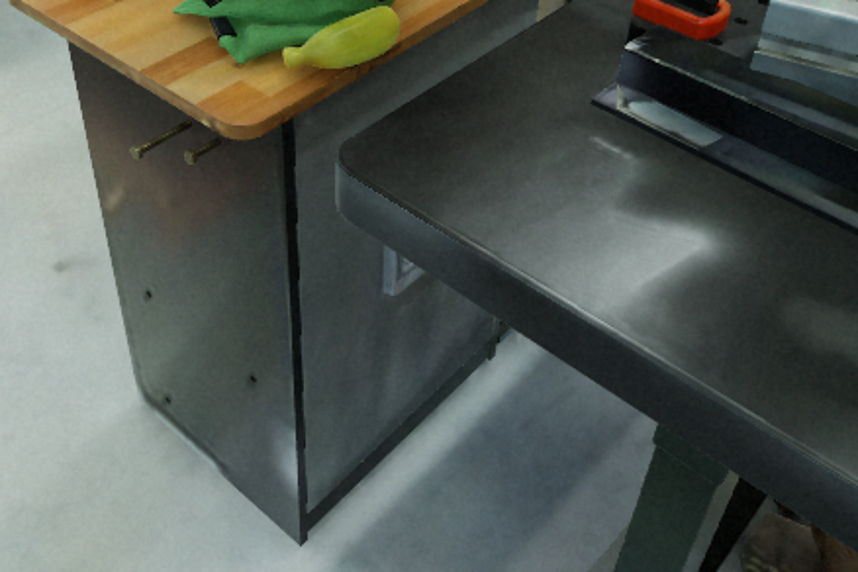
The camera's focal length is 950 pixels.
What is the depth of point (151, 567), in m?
0.97
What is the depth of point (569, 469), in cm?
107.0
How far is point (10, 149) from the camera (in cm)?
152.3
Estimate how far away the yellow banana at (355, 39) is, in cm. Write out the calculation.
Real span: about 8.8 cm
Edge pixels: (286, 66), (399, 23)
Span in the image = sqrt((399 - 286)^2 + (66 - 23)^2) = 121 px
Distance from the camera = focal length * real span / span in the image = 950 * 8.8 / 121 = 69.1 cm
